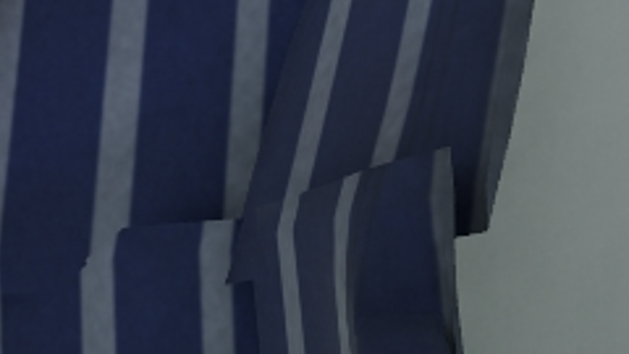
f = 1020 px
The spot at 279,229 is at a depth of seven inches.
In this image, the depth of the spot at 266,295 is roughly seven inches.
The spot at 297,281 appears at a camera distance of seven inches.
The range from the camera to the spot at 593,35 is nine inches.
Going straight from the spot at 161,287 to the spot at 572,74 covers four inches.
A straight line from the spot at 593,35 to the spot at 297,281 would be four inches long.
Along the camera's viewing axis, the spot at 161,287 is eight inches out.
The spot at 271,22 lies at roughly eight inches from the camera.
